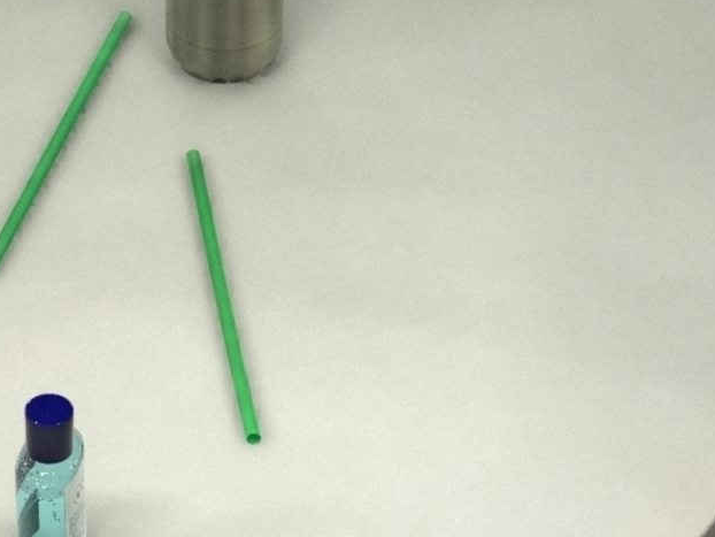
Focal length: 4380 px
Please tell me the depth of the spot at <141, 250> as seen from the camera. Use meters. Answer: roughly 2.45m
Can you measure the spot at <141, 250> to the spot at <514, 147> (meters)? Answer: roughly 0.23m
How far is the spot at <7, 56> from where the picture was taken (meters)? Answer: roughly 2.58m
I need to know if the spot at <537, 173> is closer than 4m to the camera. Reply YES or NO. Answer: YES
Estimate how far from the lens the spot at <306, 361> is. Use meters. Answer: roughly 2.38m
